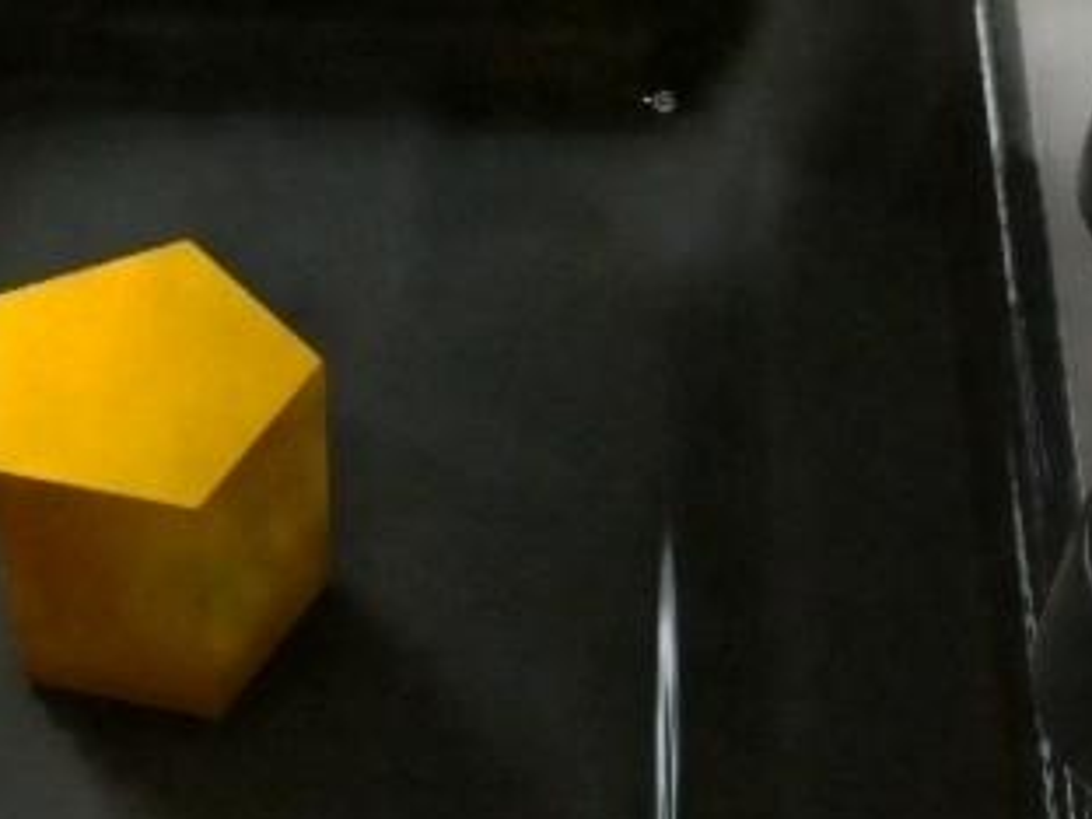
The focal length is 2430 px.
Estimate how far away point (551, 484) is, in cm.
30.7
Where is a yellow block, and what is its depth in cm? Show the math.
Location: (197, 516)
Opposite edges: (154, 249), (154, 706)
Span in pixels = 706 - 249 = 457 px
Physical span ≈ 5.2 cm
Distance from the camera = focal length × physical span / span in pixels = 2430 × 5.2 / 457 = 27.6 cm
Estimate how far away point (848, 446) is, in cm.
26.4
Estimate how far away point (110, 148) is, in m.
0.342
